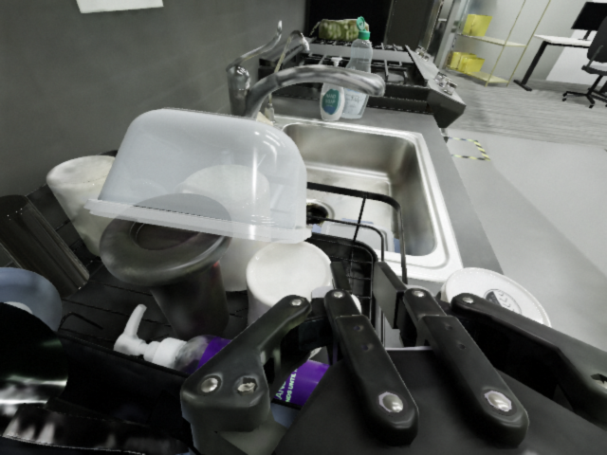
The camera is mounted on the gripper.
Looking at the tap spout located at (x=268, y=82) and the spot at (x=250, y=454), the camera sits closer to the spot at (x=250, y=454).
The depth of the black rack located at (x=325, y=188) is 33.8 cm.
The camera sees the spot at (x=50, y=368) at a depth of 11.4 cm.
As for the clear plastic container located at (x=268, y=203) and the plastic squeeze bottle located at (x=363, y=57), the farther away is the plastic squeeze bottle.
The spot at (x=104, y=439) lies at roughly 11.3 cm from the camera.
